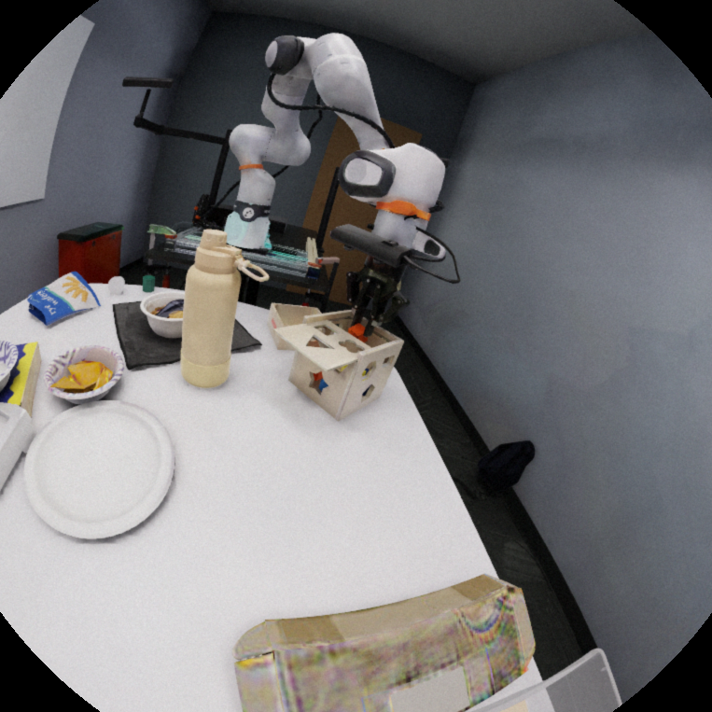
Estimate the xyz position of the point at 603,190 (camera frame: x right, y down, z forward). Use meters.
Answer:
(1.327, -0.886, 1.063)

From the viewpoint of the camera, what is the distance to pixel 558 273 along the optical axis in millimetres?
1396

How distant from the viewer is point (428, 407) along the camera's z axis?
82.42 inches

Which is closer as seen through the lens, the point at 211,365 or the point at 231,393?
the point at 211,365

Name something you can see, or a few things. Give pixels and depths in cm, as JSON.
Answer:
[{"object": "patterned bowl", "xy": [61, 360], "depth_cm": 34.3}, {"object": "white plate", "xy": [97, 495], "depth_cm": 24.2}, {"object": "white bowl", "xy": [161, 325], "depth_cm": 52.6}, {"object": "wooden shape sorter box", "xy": [338, 397], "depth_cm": 51.9}, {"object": "beige water bottle", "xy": [199, 345], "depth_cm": 43.9}, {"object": "backpack", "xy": [511, 457], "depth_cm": 141.0}]

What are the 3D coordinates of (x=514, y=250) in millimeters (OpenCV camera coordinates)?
(1072, -712, 1767)

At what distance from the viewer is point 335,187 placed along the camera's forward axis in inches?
48.14

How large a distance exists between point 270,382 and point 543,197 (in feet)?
6.52

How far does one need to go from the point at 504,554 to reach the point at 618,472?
0.66 meters

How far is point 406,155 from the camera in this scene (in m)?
0.41

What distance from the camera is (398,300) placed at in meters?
0.50

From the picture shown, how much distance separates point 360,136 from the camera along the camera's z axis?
0.51 metres

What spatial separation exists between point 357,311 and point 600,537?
1.41m

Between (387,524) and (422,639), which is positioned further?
(387,524)

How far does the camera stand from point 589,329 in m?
1.17

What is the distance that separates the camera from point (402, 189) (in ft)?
1.39

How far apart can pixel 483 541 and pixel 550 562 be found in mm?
394

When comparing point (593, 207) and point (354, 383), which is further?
point (593, 207)
